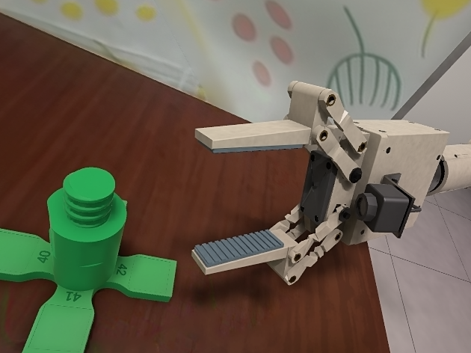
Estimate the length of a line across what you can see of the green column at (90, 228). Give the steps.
Real size: about 4.3 cm
Endpoints: (49, 231), (124, 226)
Size in pixels = sqrt((124 - 49)^2 + (231 - 226)^2) = 75 px
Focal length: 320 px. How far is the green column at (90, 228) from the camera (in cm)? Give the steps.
Distance from the camera = focal length * real size / size in pixels = 320 * 4.3 / 75 = 18.3 cm
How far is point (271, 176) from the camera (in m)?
0.410
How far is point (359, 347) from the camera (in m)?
0.315
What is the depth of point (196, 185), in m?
0.344
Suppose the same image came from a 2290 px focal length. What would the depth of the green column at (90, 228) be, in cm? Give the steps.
Distance from the camera = focal length * real size / size in pixels = 2290 * 4.3 / 75 = 131.3 cm
